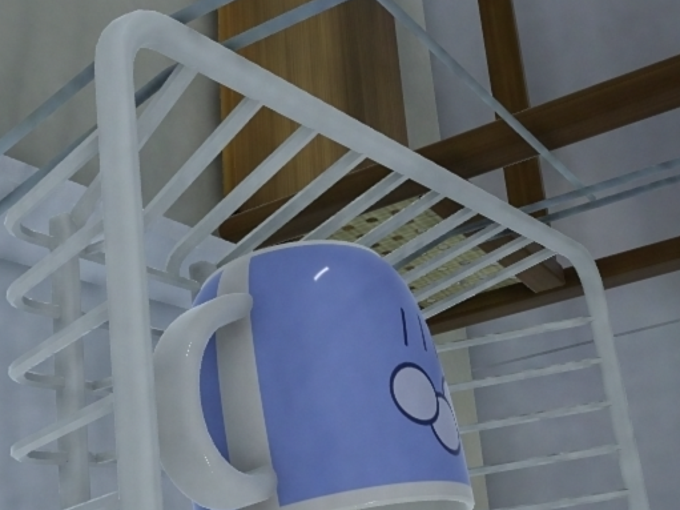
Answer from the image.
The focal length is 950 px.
Tell me the distance from the viewpoint to the blue mug @ (x=249, y=408). Roughly is fine.
=> 27 centimetres
Please give distance of the blue mug @ (x=249, y=408) from the surface at (x=76, y=189). Roughly is fine.
=> 11 centimetres
If I'm looking through this camera, how far away is the surface at (x=84, y=458)? Roughly is fine.
=> 27 centimetres
For this image, determine the depth of the surface at (x=666, y=253). Roughly is fine.
=> 51 centimetres
Please identify which of the surface at (x=592, y=45) and the surface at (x=141, y=153) is nearest the camera.
=> the surface at (x=141, y=153)
